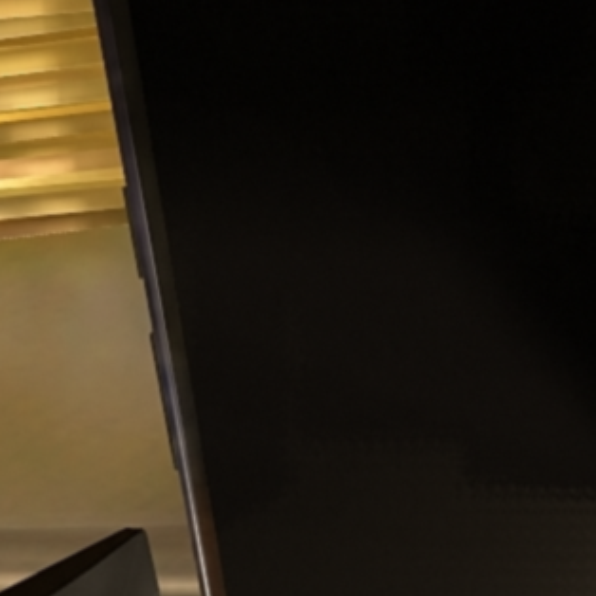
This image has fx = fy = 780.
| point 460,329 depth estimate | 10 centimeters |
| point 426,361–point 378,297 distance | 1 centimeter |
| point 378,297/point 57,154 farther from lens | point 57,154 |
